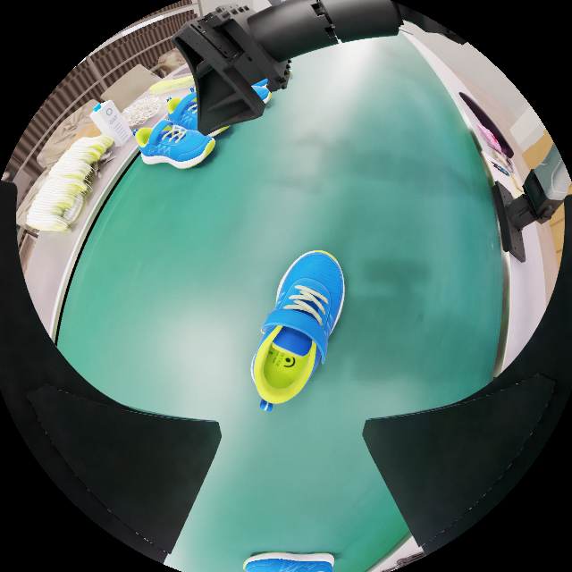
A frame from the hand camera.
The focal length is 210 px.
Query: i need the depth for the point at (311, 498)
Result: The point at (311, 498) sits 7.4 inches from the camera.
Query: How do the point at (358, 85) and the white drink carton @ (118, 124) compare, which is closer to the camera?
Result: For the point at (358, 85) versus the white drink carton @ (118, 124), closer to the camera is the white drink carton @ (118, 124).
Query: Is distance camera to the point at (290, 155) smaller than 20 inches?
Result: Yes.
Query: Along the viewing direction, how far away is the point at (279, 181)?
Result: The point at (279, 181) appears at a camera distance of 11.1 inches.
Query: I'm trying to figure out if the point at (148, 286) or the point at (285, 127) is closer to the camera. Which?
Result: Between the point at (148, 286) and the point at (285, 127), the one closer to the camera is the point at (148, 286).
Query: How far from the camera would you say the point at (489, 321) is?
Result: The point at (489, 321) is at a depth of 9.6 inches.
